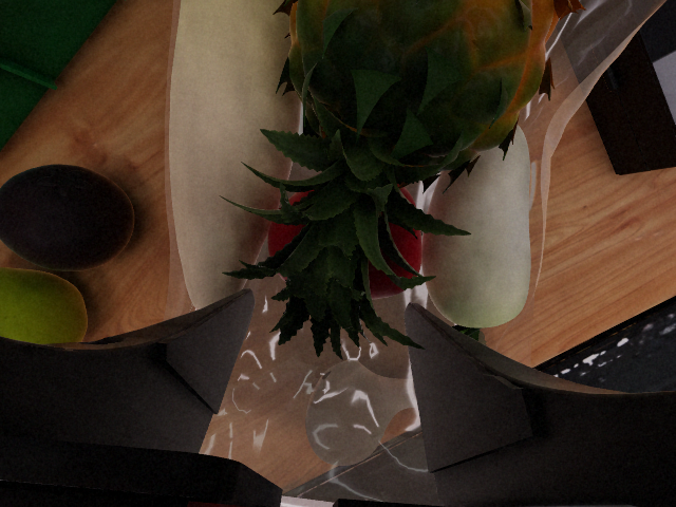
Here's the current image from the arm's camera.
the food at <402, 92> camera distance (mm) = 84
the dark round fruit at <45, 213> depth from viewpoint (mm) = 134
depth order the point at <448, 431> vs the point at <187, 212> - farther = point at <187, 212>
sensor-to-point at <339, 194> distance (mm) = 88
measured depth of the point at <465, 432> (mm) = 80
